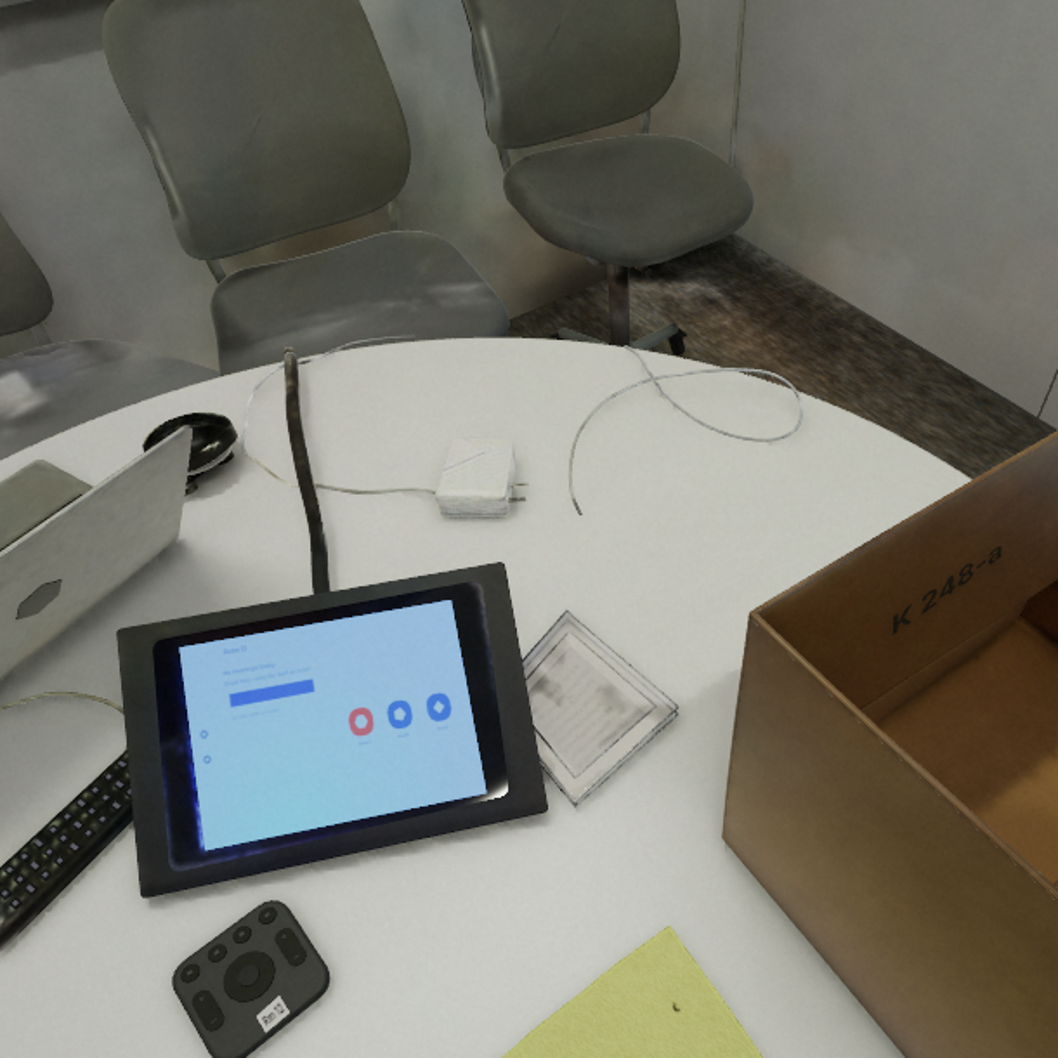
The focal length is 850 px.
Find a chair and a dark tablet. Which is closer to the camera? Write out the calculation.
Chair: pixel (250, 103), depth ~ 147.3 cm
Dark tablet: pixel (210, 737), depth ~ 63.6 cm
Compare the depths: 63.6 < 147.3
Answer: dark tablet
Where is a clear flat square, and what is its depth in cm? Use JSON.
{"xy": [611, 724], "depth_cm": 70.0}
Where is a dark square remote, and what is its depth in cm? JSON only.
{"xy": [266, 991], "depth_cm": 57.1}
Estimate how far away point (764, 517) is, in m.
0.875
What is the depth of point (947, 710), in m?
0.709
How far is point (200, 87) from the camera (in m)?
1.410
